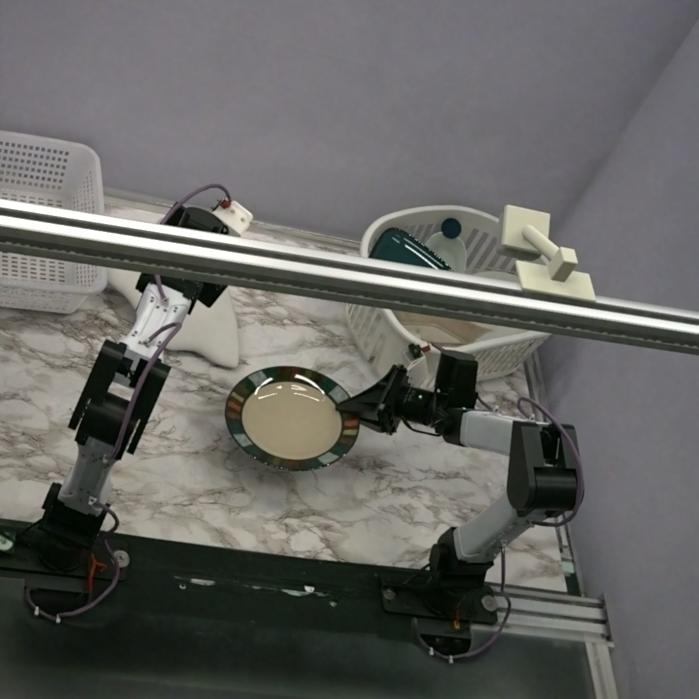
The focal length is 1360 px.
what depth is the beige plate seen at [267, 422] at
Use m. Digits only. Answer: 2.22
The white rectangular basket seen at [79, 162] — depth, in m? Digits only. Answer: 2.43
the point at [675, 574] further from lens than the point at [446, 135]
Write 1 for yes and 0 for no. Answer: 0
